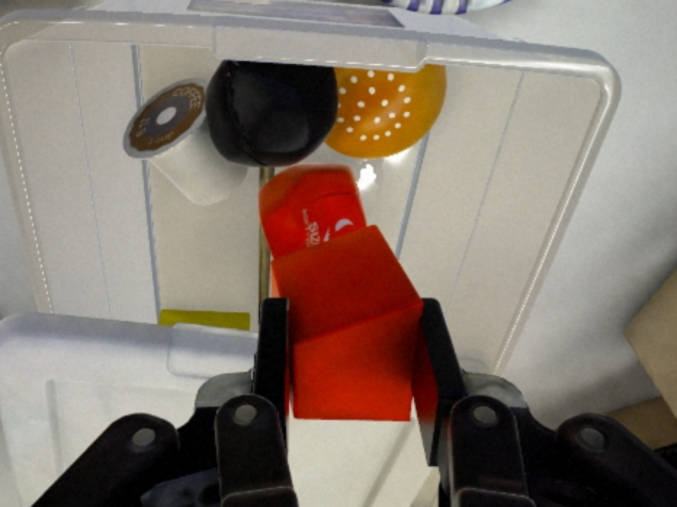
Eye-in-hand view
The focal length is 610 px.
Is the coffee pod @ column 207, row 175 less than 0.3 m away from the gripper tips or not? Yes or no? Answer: yes
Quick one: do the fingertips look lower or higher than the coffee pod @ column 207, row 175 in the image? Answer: lower
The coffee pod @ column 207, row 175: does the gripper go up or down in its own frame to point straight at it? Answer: down
